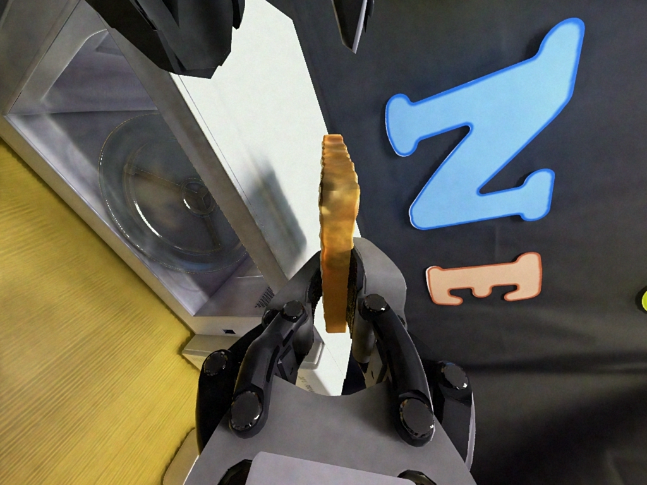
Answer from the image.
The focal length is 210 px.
farther object (the toast slice located at <335, 171> | the point at <36, 50>):
the point at <36, 50>
the point at <123, 58> depth:
22.5 centimetres
the point at <100, 220> distance to camera:
23.7 centimetres
depth at the point at <86, 66>:
21.5 centimetres
the toast slice located at <335, 171> distance from the point at <86, 66>:
31.9 centimetres
